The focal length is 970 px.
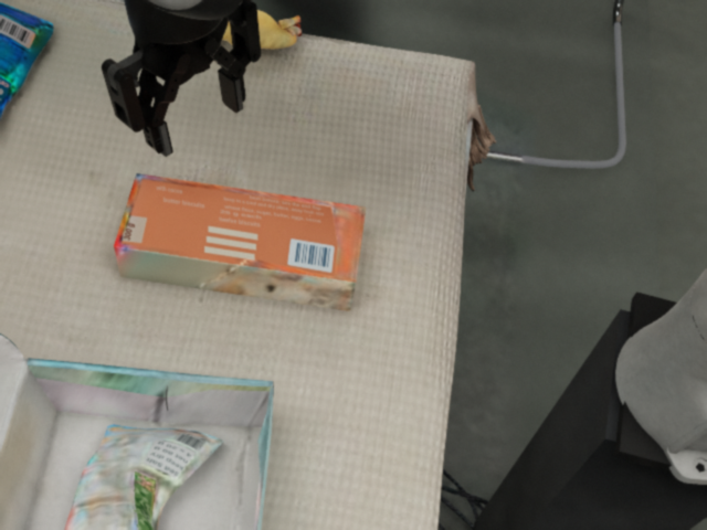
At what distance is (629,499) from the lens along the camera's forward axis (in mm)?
982

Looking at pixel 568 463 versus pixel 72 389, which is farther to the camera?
pixel 568 463

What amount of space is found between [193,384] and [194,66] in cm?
25.7

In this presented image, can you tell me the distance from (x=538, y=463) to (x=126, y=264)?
0.560 m

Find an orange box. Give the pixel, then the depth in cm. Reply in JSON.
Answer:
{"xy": [257, 265], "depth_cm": 87.5}

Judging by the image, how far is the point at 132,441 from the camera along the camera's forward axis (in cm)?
80.1

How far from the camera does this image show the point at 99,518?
0.741 metres

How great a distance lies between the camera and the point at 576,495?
3.300 ft

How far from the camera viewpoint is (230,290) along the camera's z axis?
36.00 inches

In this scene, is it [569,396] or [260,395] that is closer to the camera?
[260,395]

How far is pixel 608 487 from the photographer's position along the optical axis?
3.181 ft

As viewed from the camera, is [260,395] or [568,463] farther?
[568,463]

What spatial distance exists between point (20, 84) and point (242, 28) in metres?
0.322

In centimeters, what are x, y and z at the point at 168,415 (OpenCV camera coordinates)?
(-15.8, 12.9, 83.1)

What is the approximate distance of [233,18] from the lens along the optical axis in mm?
797

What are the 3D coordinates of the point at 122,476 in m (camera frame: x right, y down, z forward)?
(-0.184, 0.168, 0.773)

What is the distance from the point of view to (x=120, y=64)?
747 millimetres

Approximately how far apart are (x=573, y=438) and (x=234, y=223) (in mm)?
419
